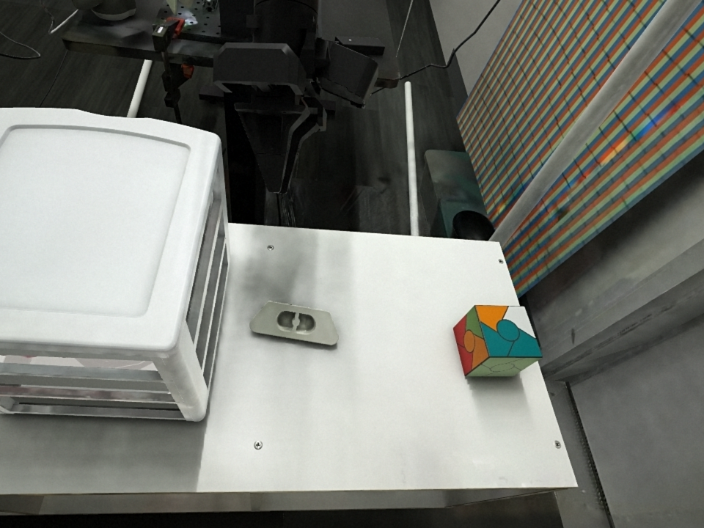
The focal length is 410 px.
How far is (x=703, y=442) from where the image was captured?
96.1 cm

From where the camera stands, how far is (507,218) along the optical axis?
87.0cm

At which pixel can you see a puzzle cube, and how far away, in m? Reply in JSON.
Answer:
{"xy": [493, 344], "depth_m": 0.416}

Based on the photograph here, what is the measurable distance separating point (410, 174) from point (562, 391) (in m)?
0.970

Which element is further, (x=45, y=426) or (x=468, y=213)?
(x=468, y=213)

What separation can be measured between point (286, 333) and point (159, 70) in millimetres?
1932

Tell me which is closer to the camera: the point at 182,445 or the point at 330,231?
the point at 182,445

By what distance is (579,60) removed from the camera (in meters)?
1.149

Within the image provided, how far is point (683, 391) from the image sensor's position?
1.014 m

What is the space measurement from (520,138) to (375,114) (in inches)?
32.43

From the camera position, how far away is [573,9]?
3.908ft

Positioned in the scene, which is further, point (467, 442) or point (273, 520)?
point (273, 520)

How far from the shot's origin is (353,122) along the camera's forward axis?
1924 millimetres

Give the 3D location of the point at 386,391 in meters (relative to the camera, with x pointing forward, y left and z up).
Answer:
(0.426, -0.035, -0.131)

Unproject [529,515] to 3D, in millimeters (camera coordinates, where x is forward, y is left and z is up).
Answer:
(1138, -472, -672)

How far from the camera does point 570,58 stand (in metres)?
1.185

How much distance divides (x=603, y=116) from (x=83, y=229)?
713mm

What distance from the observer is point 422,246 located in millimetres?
545
